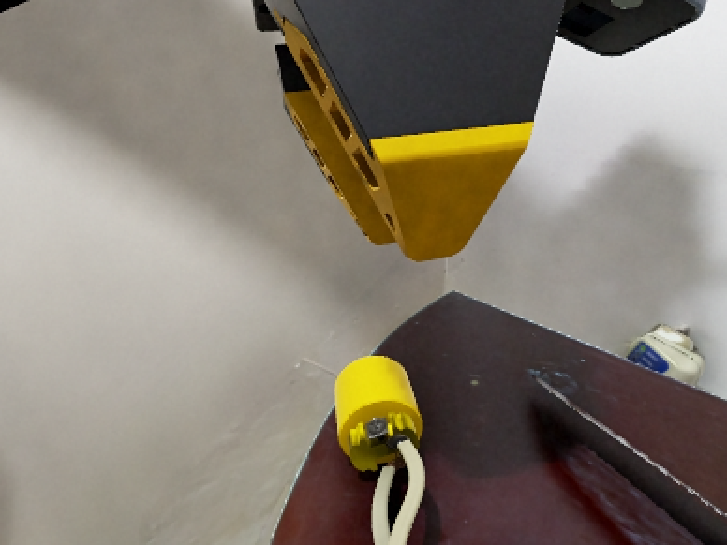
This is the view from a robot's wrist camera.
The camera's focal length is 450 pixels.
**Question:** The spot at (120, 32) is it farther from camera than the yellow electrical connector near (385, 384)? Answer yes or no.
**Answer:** Yes

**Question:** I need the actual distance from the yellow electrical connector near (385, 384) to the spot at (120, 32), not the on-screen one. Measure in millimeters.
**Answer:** 396 mm

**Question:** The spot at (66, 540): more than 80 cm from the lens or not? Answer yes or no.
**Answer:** No

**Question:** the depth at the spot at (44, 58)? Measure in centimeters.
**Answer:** 38.0 cm

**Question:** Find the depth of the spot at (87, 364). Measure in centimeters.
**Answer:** 47.9 cm

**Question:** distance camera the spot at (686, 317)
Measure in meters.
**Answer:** 0.390 m

